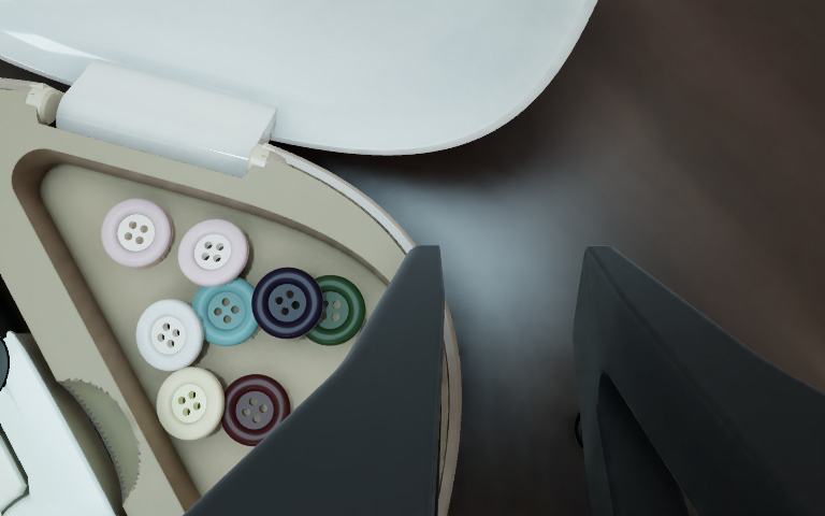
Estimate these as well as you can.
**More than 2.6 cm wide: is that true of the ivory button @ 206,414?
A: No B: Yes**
A

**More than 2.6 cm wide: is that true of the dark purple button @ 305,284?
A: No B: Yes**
A

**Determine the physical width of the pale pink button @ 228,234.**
1.1 cm

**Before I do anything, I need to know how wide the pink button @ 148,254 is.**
1.1 cm

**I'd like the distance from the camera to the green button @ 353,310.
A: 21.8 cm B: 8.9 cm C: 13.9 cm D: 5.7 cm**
C

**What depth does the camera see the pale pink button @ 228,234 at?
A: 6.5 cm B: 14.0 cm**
B

